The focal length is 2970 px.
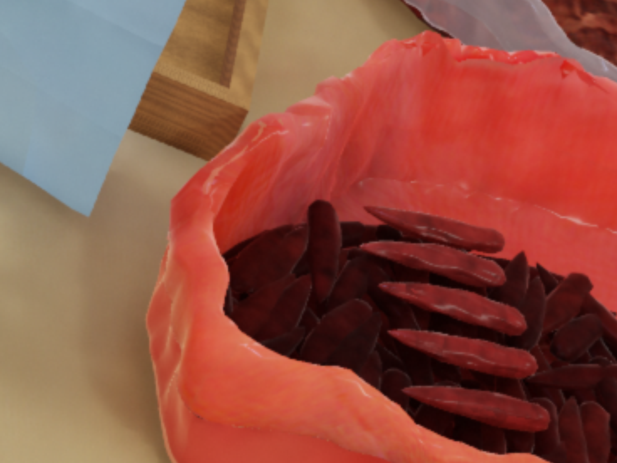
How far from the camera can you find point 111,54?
0.914 metres

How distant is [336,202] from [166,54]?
0.265ft

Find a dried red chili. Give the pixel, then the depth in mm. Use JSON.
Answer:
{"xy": [465, 265], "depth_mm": 956}

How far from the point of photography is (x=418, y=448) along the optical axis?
853 millimetres

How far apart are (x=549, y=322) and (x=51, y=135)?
17.4cm

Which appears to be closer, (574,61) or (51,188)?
(51,188)

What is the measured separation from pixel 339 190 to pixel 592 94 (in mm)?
102

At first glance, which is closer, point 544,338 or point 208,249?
point 208,249

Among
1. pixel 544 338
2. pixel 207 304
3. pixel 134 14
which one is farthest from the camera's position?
pixel 544 338

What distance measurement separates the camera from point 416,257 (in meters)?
0.950

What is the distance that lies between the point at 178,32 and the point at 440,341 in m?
0.181

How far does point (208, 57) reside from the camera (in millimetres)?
1035

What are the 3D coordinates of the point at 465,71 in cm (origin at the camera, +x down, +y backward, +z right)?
(-5.5, -102.4, 5.4)

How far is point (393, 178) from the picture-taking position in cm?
102.4

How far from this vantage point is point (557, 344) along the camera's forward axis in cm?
95.8

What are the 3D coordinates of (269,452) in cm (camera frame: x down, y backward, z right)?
(6.4, -85.9, -1.1)

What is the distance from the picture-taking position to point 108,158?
3.042 ft

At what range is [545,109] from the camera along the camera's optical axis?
1.040m
